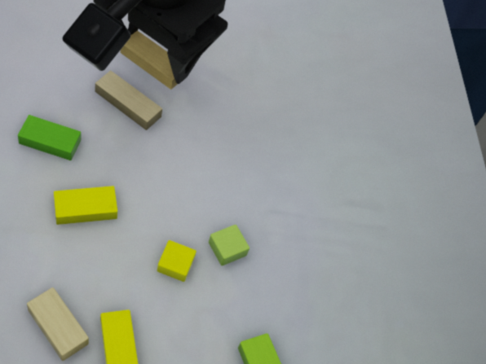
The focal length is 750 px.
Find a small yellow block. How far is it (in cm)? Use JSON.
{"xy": [180, 262], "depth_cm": 68.4}
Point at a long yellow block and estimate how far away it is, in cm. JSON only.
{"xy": [112, 328], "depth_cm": 64.4}
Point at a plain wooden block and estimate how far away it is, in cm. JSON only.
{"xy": [65, 323], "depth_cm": 64.1}
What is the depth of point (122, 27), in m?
0.628
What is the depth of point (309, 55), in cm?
85.5
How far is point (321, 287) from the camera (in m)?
0.701
